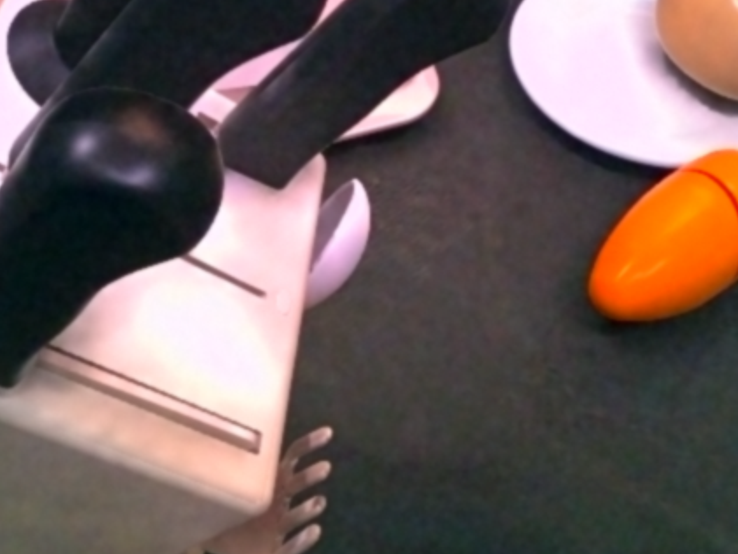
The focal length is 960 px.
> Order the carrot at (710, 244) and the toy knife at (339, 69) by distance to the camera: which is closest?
The toy knife is closest.
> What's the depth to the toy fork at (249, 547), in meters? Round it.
0.16 m, roughly.
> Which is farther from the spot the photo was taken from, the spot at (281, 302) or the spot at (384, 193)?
Probably the spot at (384, 193).
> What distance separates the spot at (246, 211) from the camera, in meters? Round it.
Close to 0.16 m.
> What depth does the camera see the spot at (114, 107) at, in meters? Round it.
It's roughly 0.08 m from the lens.
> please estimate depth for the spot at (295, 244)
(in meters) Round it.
Depth: 0.17 m.
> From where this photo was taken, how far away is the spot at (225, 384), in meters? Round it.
That's 0.15 m.
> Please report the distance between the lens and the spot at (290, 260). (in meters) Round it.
Roughly 0.16 m.
